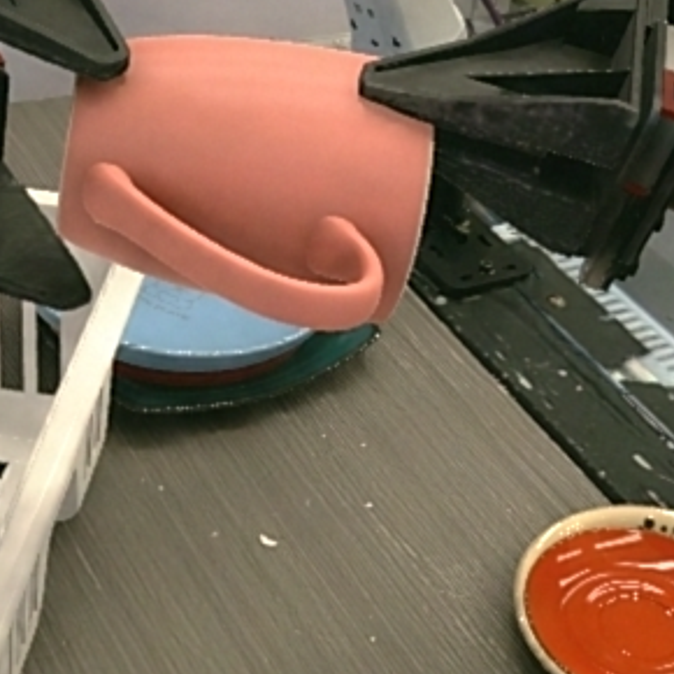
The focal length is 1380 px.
- distance from the spot at (63, 101) to the orange-red saucer located at (663, 598): 63.7 centimetres
- farther of the spot at (447, 342) and the orange-red saucer located at (663, 598): the spot at (447, 342)
- which farther the spot at (247, 184) or the spot at (463, 410): the spot at (463, 410)
- the spot at (484, 340) depth: 88.2 centimetres
- camera-nearest of the spot at (63, 101) and the spot at (600, 240): the spot at (600, 240)
- d(the spot at (173, 40), the spot at (463, 410)): 45.6 centimetres
- Euclidean the spot at (247, 184)–the spot at (600, 240): 10.9 centimetres
- the spot at (173, 40) depth (from camera): 40.6 centimetres
